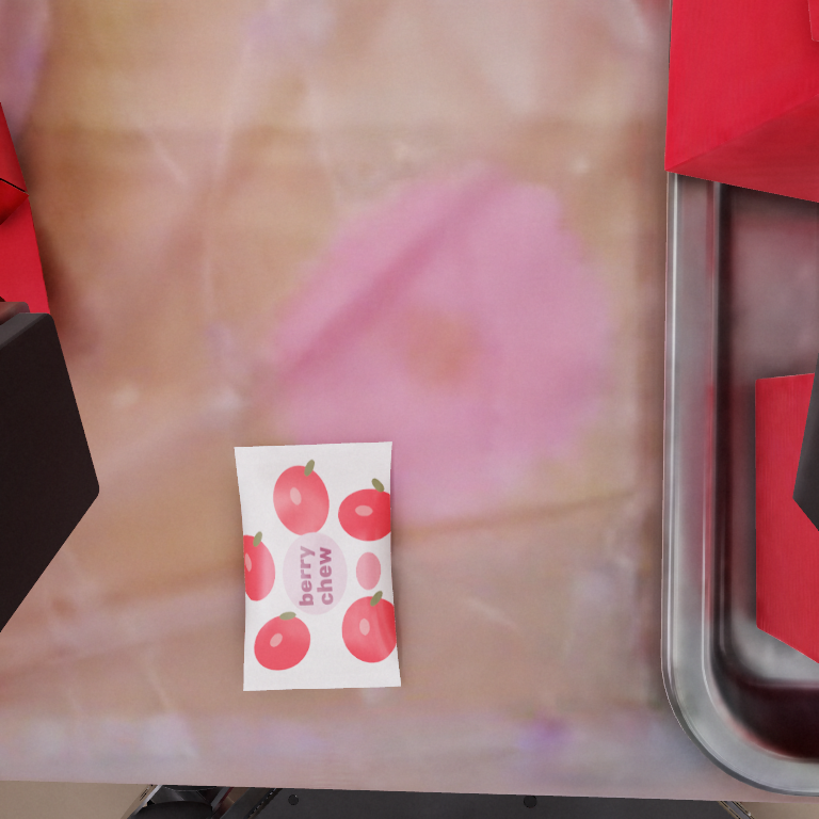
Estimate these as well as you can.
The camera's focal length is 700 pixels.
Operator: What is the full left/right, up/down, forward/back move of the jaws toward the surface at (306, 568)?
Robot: left 32 millimetres; down 88 millimetres; forward 74 millimetres
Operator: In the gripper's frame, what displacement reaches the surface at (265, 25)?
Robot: left 46 millimetres; up 39 millimetres; forward 152 millimetres
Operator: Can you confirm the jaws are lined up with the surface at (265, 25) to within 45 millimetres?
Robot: no
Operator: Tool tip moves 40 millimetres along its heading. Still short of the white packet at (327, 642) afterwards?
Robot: yes
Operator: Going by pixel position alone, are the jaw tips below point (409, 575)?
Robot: no
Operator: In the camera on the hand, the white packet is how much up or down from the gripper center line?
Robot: down 108 millimetres
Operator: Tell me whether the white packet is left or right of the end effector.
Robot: left
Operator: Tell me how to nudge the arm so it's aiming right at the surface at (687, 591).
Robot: right 64 millimetres; down 85 millimetres
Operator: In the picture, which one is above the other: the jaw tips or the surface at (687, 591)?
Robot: the jaw tips
